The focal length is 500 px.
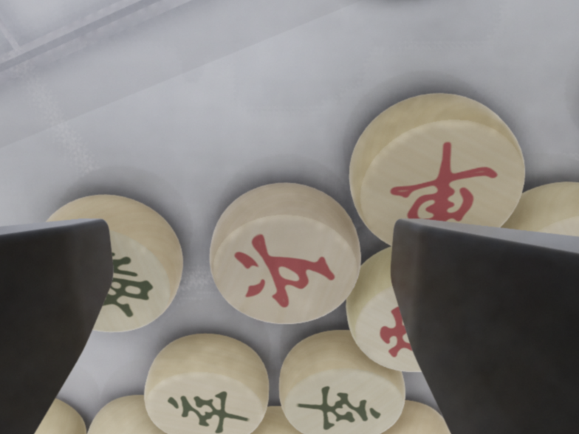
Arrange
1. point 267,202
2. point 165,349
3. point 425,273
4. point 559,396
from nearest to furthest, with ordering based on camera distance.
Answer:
point 559,396 < point 425,273 < point 267,202 < point 165,349

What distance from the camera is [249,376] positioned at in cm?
14.5

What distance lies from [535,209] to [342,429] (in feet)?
0.278

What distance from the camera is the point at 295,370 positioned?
0.474 ft

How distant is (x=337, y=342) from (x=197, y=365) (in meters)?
0.039

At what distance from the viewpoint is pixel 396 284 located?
0.255ft

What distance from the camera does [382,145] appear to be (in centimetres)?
10.0

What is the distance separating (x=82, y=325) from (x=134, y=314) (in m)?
0.061

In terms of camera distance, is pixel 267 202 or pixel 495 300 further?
pixel 267 202

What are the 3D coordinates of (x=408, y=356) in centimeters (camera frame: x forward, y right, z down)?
(13.6, 3.1, 3.6)

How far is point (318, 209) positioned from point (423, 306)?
1.98 inches

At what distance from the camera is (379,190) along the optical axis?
0.106 metres

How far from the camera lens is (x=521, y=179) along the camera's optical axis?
0.104 meters

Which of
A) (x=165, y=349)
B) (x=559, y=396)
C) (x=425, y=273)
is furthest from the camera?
(x=165, y=349)

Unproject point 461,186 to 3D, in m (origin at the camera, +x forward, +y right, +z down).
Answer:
(0.105, 0.036, -0.007)

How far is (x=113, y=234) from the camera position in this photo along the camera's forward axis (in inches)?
4.43

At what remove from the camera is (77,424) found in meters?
0.170

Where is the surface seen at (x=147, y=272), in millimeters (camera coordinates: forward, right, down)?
(119, -33, 13)

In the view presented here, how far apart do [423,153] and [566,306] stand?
6.5cm

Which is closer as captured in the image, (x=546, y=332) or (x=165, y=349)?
(x=546, y=332)

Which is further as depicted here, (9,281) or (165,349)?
(165,349)

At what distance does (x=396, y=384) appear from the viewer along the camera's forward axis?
0.472ft

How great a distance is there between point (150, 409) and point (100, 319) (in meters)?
0.037
